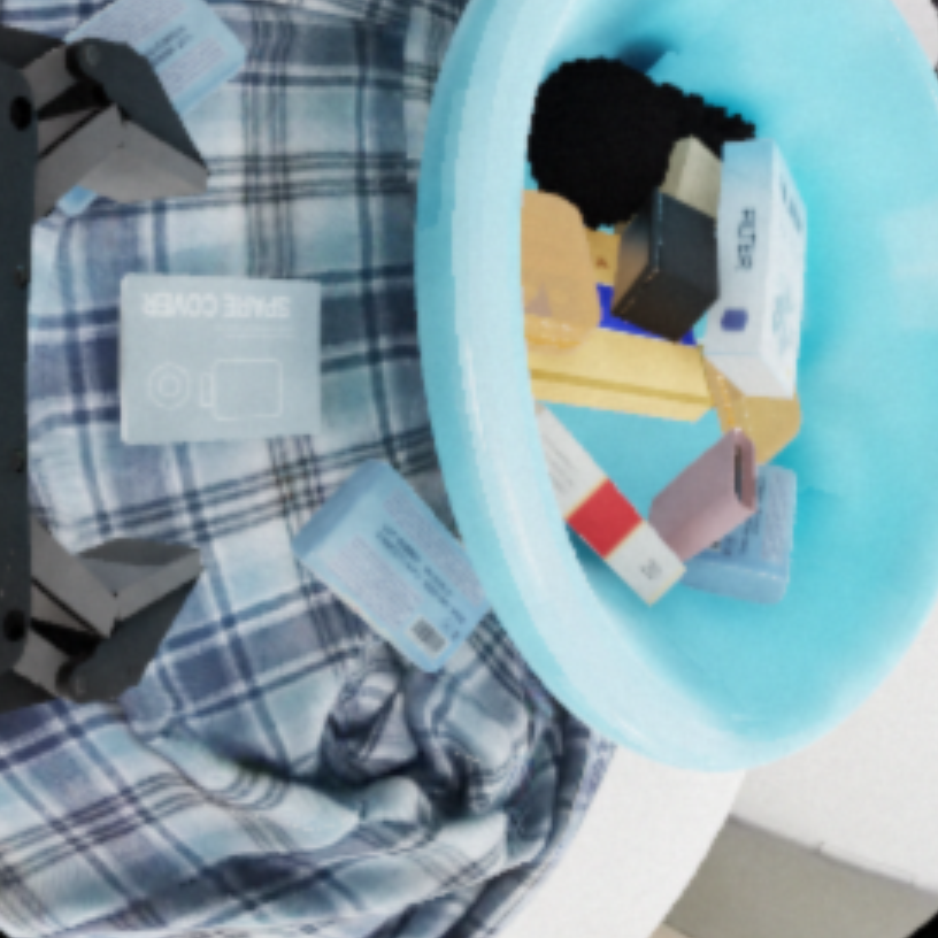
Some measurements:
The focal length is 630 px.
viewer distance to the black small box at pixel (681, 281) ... 19.7 cm
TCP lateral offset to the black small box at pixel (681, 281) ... 14.2 cm to the right
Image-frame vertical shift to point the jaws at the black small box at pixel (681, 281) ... up
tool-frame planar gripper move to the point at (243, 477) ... 0.1 cm to the right, then 3.4 cm down
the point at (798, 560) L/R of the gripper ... right
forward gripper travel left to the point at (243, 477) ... 3.6 cm
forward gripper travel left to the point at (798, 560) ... 12.3 cm
